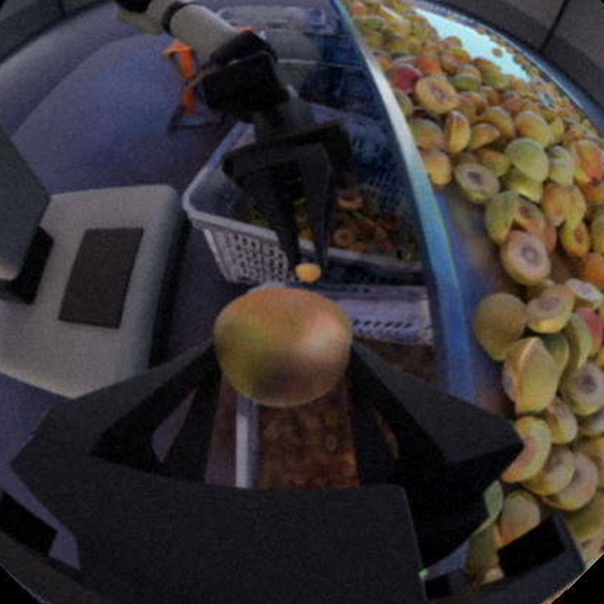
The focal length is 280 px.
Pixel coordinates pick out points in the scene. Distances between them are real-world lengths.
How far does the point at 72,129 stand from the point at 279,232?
4.736 feet

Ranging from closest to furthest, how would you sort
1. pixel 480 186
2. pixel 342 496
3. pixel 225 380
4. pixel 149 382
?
pixel 342 496 → pixel 149 382 → pixel 480 186 → pixel 225 380

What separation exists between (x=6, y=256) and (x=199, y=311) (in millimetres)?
431

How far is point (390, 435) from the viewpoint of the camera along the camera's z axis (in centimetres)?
44.8

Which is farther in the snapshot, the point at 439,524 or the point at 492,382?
the point at 492,382

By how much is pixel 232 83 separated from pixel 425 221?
0.572ft

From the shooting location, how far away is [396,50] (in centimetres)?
40.2

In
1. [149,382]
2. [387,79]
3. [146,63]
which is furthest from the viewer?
[146,63]

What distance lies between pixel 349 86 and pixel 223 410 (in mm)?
956

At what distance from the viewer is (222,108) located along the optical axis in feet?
0.42

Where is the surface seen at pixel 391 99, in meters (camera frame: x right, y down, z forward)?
(0.113, -0.246, 0.276)

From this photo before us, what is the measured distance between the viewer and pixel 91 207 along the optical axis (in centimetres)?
48.3

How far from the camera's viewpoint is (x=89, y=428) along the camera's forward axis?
0.04 meters

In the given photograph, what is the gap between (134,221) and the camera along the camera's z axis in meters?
0.48

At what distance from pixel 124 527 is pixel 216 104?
170 millimetres

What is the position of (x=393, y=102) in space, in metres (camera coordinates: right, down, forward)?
(0.113, -0.239, 0.273)

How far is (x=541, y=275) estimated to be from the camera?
0.23 metres

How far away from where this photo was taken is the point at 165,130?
0.81 m

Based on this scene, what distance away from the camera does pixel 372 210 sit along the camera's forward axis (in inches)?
27.03

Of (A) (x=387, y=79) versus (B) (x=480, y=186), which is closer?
(B) (x=480, y=186)

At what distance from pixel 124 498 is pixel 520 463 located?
0.28 m

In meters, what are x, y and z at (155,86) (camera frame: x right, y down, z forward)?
(-0.712, -1.024, 0.959)

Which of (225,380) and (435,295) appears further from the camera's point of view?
(225,380)
